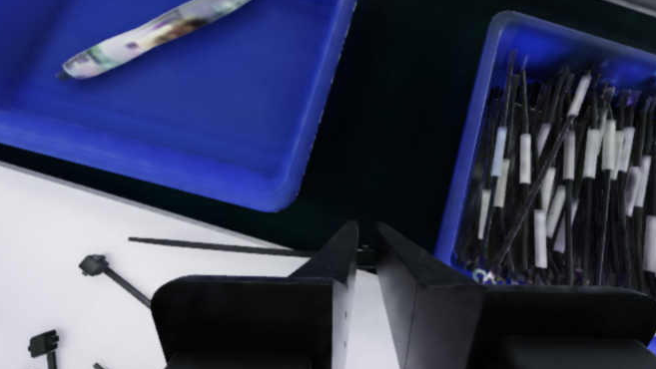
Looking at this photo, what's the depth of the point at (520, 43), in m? 0.135 metres or so.
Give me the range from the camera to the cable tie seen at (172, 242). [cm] Maybe 11.2 centimetres.
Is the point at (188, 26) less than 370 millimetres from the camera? Yes.
